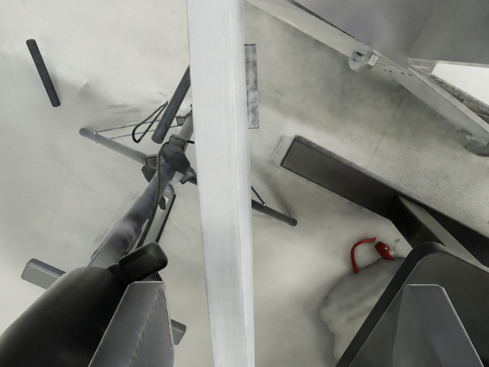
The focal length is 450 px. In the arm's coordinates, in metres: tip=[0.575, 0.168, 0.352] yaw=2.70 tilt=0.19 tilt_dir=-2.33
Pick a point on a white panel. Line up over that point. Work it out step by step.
White panel: at (229, 59)
Going straight down, the gripper lands at: (257, 96)
Error right in the picture ~ -0.011 m
Error up in the picture ~ 0.048 m
Picture right, in the arm's axes = (cos(yaw), sin(yaw)) = (cos(2.70), sin(2.70)) = (-0.904, 0.427)
Picture up, in the arm's axes = (-sin(yaw), cos(yaw)) = (-0.427, -0.904)
Move = error right * picture right + error up * picture up = -0.011 * (-0.904, 0.427) + 0.048 * (-0.427, -0.904) = (-0.011, -0.048) m
Goal = tip + move = (0.575, 0.168) + (-0.011, -0.048) = (0.564, 0.120) m
Length of the move = sqrt((-0.011)**2 + (-0.048)**2) = 0.049 m
Lined up before moving (within 0.02 m)? 0.049 >= 0.02, so no
